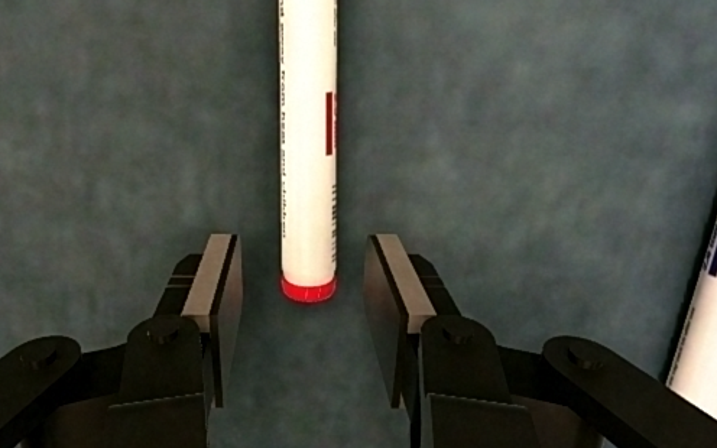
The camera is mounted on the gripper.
**Question:** Give me the depth of the spot at pixel (x=351, y=80).
1. 139 mm
2. 92 mm
**Answer:** 1

**Question:** Please tell me the depth of the spot at pixel (x=550, y=61) as seen from the camera.
1. 235 mm
2. 145 mm
3. 89 mm
**Answer:** 2

**Question:** Could you work out the distance between the spot at pixel (x=550, y=61) and the spot at pixel (x=0, y=242)?
1. 166 mm
2. 323 mm
**Answer:** 1

**Question:** Need depth of the spot at pixel (x=691, y=406) from the camera.
1. 54 mm
2. 79 mm
**Answer:** 2

**Question:** Which lies at a shorter distance from the camera: the spot at pixel (x=583, y=152) or the spot at pixel (x=302, y=178)?
1. the spot at pixel (x=302, y=178)
2. the spot at pixel (x=583, y=152)
**Answer:** 1

**Question:** i need the depth for the spot at pixel (x=463, y=214)
1. 155 mm
2. 77 mm
3. 38 mm
4. 313 mm
**Answer:** 1

**Question:** the camera and the spot at pixel (x=0, y=242) more than 300 mm apart?
1. No
2. Yes
**Answer:** 1

**Question:** Estimate how far the spot at pixel (x=583, y=152) lies from the spot at pixel (x=302, y=178) in the physical scene.
1. 81 mm
2. 54 mm
**Answer:** 1

